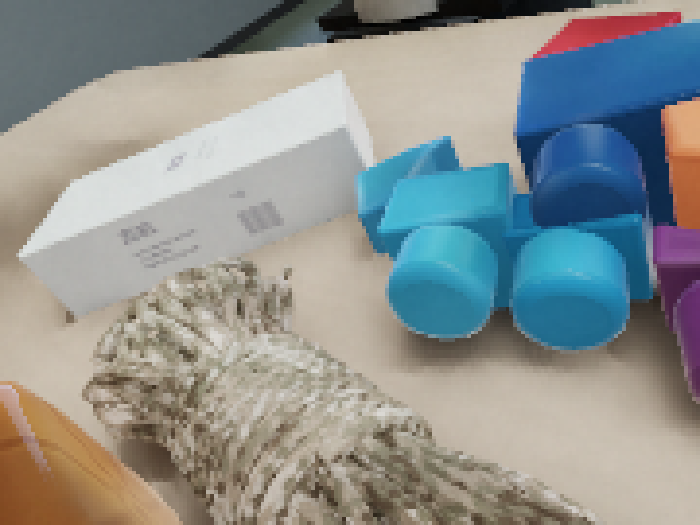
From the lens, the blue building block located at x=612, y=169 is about 0.115 m away.
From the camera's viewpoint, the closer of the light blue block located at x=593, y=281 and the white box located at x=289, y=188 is the light blue block.
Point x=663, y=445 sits 0.107 m from the camera.
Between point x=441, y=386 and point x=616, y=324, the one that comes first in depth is point x=616, y=324.
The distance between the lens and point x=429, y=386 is 0.143 m.
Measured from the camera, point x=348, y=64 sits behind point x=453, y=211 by 0.224 m.
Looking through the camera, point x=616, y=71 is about 0.138 m away.
